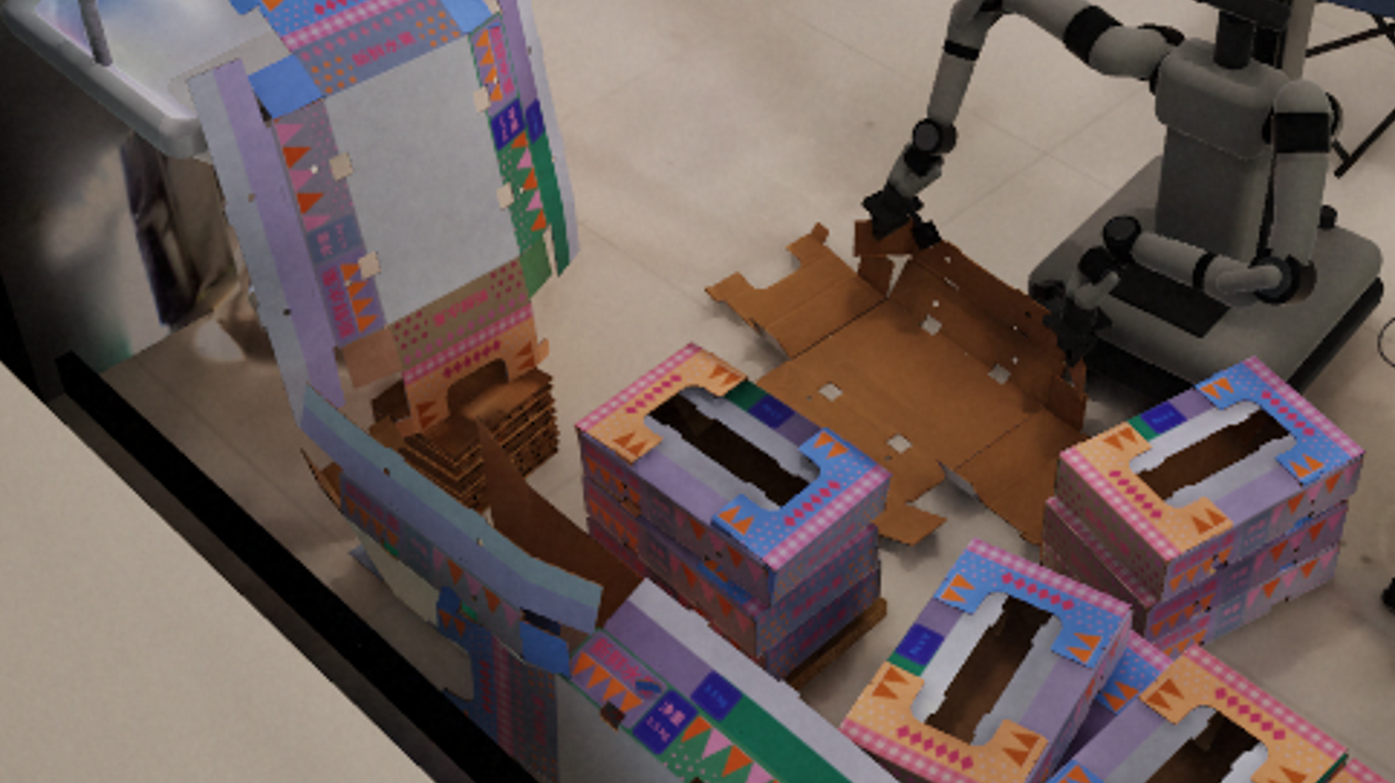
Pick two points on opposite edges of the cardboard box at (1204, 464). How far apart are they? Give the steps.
True size ≈ 27.0 cm
Edges: (1167, 398), (1253, 550)
Size in pixels = √((1253 − 1167)² + (550 − 398)²) = 175 px
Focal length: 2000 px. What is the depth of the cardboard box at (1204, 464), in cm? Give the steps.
Distance = focal length × true size ÷ size in pixels = 2000 × 27.0 ÷ 175 = 308.6 cm
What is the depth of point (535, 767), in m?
2.88
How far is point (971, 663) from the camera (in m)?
2.81
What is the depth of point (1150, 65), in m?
3.27
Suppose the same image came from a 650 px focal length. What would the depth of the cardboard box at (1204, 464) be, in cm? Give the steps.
Distance = focal length × true size ÷ size in pixels = 650 × 27.0 ÷ 175 = 100.3 cm
